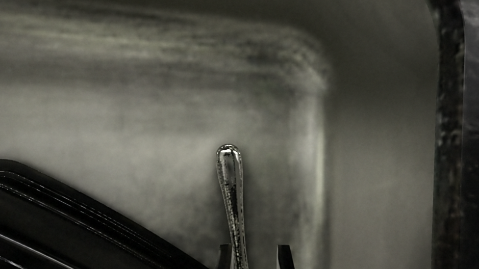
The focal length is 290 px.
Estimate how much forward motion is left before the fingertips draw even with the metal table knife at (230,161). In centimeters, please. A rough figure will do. Approximately 7 cm.
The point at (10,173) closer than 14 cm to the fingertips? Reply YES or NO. NO.
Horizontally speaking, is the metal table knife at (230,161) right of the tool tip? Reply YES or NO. NO.
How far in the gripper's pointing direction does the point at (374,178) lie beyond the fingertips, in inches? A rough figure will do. 1 in or so.
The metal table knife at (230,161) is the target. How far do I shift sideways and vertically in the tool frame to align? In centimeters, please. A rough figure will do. It's 2 cm to the left and 4 cm up.
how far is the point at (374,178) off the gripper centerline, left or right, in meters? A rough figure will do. That's 0.07 m to the right.
